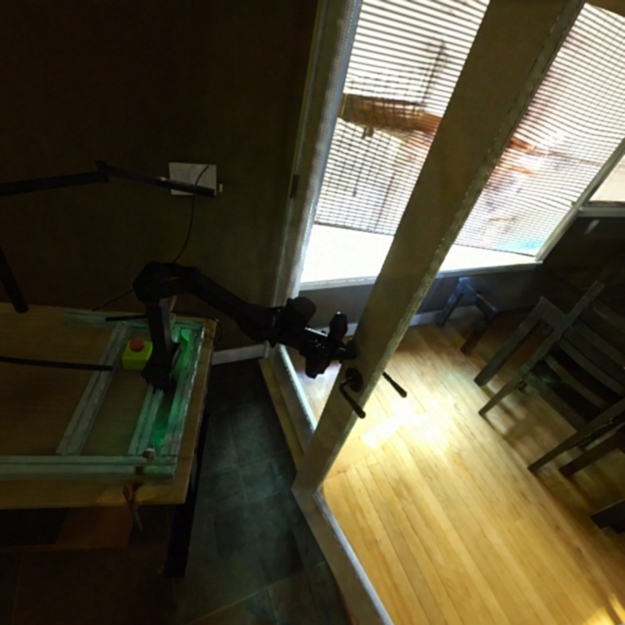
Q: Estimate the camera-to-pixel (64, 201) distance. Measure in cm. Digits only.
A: 114
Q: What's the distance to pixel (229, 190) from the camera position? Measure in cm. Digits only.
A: 133
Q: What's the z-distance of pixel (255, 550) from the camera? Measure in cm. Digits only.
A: 136
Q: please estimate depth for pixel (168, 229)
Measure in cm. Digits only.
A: 134
